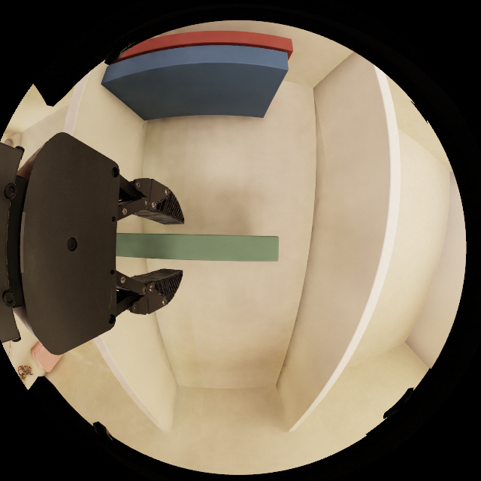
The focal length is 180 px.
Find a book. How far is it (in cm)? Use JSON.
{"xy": [190, 250], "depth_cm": 17.1}
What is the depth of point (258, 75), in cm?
14.9
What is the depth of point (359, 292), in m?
0.199
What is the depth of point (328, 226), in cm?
29.2
